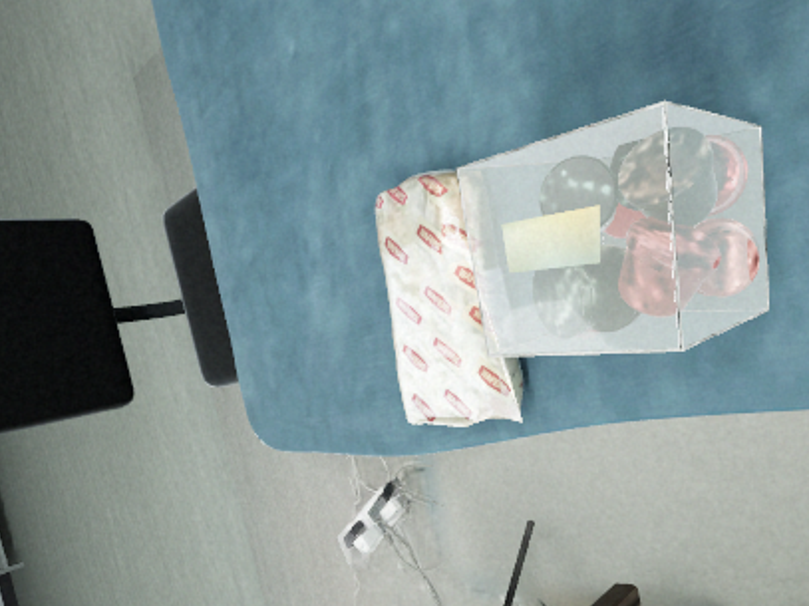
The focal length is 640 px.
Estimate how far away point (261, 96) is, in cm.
49.4
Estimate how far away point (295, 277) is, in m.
0.508
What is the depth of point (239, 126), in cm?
52.0
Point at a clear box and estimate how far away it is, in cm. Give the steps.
Pixel: (690, 221)
Edge pixels: (603, 121), (642, 351)
Apparent size = sqrt((642 - 603)^2 + (351 - 121)^2) = 233 px
Real size: about 7.5 cm
Depth = focal length * real size / apparent size = 640 * 7.5 / 233 = 20.6 cm
